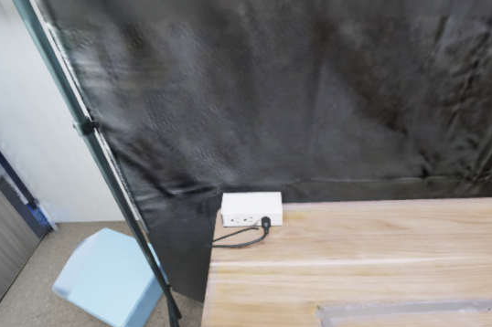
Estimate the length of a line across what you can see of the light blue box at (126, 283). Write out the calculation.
True span ≈ 45.3 cm
Opposite edges: (72, 253), (157, 301)
Span in the image = √((157 − 72)² + (301 − 253)²) = 98 px
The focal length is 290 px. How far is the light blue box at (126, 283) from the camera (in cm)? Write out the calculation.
Distance from the camera = focal length × true span / span in the image = 290 × 45.3 / 98 = 134.1 cm
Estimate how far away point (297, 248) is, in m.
0.630
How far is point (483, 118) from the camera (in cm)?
58.5
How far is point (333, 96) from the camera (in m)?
0.530
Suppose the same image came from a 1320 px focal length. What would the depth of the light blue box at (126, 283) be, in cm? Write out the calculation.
Distance from the camera = focal length × true span / span in the image = 1320 × 45.3 / 98 = 610.2 cm
